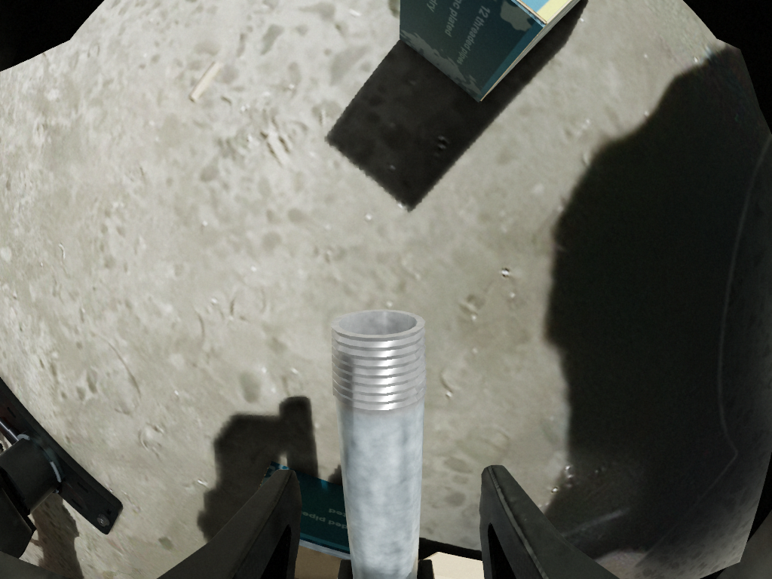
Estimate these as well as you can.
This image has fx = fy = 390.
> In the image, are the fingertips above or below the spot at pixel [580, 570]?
Above
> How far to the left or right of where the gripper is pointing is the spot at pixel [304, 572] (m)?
0.076 m to the left
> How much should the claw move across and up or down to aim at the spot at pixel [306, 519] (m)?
0.052 m to the left; 0.138 m down
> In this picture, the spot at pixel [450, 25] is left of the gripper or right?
Right
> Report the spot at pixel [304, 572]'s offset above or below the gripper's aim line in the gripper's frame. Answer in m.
0.268 m down
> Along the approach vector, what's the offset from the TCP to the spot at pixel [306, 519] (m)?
0.071 m
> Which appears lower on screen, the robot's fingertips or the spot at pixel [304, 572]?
The spot at pixel [304, 572]
